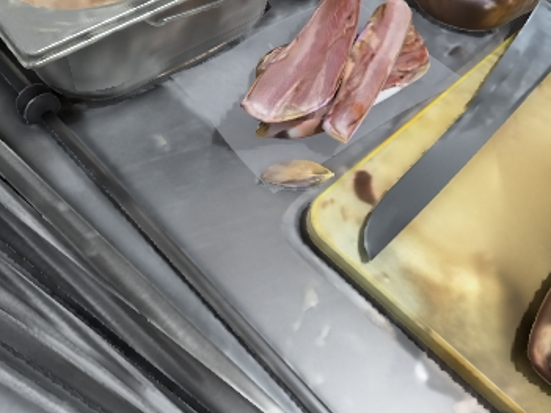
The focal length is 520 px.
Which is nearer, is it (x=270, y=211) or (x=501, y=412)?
(x=501, y=412)

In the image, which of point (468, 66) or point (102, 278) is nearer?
point (102, 278)

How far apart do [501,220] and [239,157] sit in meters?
0.178

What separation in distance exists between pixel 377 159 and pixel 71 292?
0.225 metres

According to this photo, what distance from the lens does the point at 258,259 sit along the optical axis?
13.43 inches

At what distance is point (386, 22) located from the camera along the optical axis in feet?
1.398

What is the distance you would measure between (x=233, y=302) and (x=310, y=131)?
0.141 meters

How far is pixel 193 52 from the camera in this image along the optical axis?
405 millimetres

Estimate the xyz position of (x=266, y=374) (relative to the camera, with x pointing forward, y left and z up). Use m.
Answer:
(0.304, 0.007, -0.097)

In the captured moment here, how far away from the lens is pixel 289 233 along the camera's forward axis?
35.5 cm

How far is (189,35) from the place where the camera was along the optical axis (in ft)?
1.258

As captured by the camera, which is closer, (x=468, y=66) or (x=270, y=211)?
(x=270, y=211)

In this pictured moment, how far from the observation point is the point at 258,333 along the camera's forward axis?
31.0 centimetres

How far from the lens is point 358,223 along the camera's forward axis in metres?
0.350

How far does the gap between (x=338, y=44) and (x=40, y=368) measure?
29.7cm

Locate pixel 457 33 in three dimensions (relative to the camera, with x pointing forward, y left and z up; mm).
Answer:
(488, -154, 150)

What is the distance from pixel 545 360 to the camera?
0.998 ft
